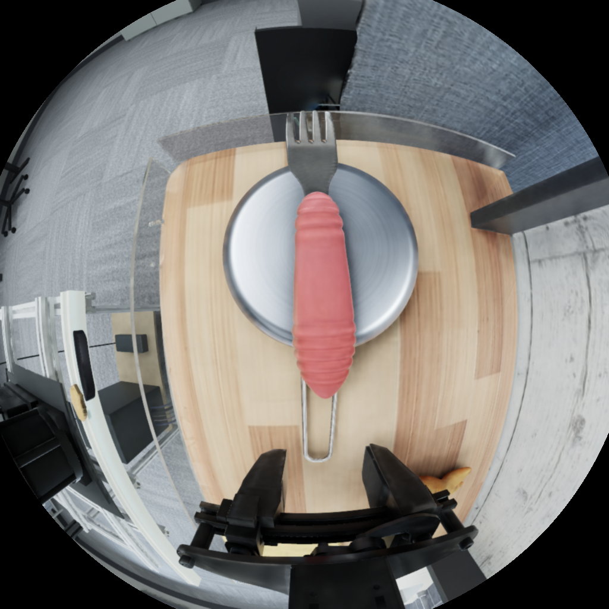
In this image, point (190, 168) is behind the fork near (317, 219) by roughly 1.6 in.
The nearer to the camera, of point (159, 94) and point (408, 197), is point (408, 197).
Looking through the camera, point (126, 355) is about 24.9 in away.
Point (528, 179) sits 5.5 in from the camera.
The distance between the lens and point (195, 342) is 4.7 in.
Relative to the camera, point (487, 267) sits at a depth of 4.7 in.
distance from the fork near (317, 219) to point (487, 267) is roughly 5.1 in
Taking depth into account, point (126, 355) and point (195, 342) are 31.0 in apart.
